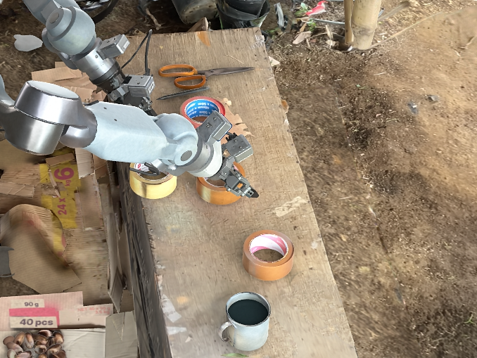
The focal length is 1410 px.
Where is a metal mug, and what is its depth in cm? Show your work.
Pixel: (255, 318)
Edge pixels: (238, 349), (255, 292)
Size in pixels = sqrt((255 - 238)**2 + (349 - 292)**2) = 59 px
Physical size ~ 11.5 cm
Distance = focal length * physical size / size in pixels = 1410 * 11.5 / 59 = 274.8 cm
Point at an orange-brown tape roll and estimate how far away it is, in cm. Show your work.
Pixel: (250, 262)
Edge pixels: (242, 255), (293, 255)
Size in pixels = 293 - 242 = 51 px
Physical size ~ 10.3 cm
Distance = focal length * physical size / size in pixels = 1410 * 10.3 / 51 = 284.8 cm
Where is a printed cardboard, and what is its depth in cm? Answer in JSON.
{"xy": [37, 314], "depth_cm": 311.1}
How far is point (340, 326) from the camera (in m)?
2.804
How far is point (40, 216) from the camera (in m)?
3.295
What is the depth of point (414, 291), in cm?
323.4
